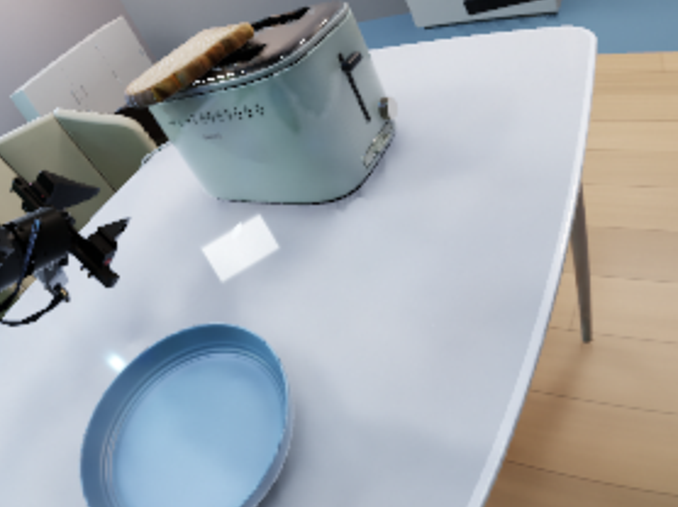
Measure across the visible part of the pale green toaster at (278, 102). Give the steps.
Actual size ≈ 20.5 cm
Opposite edges: (241, 46), (343, 199)
Apparent size = √((343 − 241)² + (199 − 46)²) = 184 px
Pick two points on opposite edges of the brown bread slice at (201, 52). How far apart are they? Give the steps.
Actual size ≈ 16.1 cm
Opposite edges: (129, 105), (244, 22)
Apparent size = √((244 − 129)² + (105 − 22)²) = 142 px
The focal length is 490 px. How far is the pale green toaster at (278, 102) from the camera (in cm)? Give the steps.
Depth = focal length × actual size ÷ apparent size = 490 × 20.5 ÷ 184 = 54.6 cm
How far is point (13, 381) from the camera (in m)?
0.550
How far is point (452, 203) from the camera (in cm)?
46.6
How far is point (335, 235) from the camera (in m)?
0.508
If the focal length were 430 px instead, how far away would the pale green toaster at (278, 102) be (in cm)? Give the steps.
Depth = focal length × actual size ÷ apparent size = 430 × 20.5 ÷ 184 = 47.9 cm
